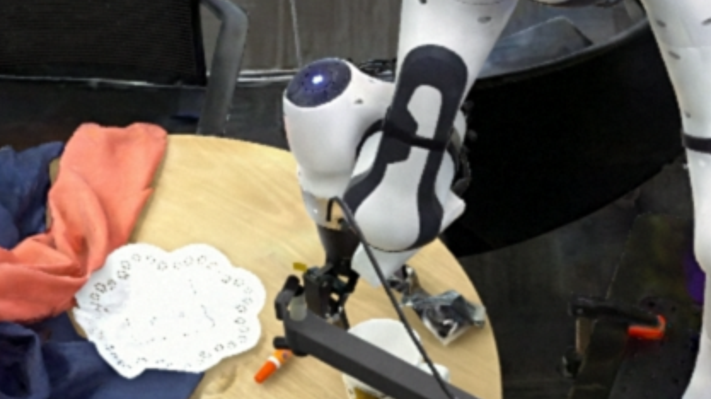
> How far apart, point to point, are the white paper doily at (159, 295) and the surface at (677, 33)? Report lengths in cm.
92 centimetres
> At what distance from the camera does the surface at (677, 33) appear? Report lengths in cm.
178 centimetres
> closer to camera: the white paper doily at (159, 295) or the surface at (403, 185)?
The surface at (403, 185)
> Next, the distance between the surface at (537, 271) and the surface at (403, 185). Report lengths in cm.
155 centimetres
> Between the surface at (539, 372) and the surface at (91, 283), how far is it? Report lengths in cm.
104 centimetres
